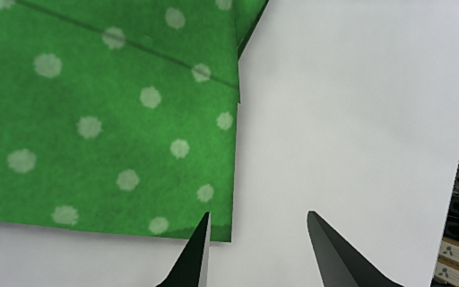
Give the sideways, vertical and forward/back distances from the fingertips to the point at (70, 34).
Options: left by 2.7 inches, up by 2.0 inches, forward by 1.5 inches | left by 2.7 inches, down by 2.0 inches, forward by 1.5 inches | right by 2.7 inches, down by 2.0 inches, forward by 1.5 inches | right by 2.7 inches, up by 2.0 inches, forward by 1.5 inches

left by 2.7 inches, up by 2.0 inches, forward by 1.5 inches

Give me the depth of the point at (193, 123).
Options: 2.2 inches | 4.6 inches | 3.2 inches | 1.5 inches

4.6 inches

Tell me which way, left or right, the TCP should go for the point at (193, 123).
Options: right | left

left

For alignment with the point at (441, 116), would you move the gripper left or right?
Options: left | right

right

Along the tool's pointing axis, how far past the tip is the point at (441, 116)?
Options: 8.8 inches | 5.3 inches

5.3 inches

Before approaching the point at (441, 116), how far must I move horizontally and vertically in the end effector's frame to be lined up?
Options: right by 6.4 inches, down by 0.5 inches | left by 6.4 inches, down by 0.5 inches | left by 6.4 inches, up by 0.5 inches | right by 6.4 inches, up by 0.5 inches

right by 6.4 inches, down by 0.5 inches

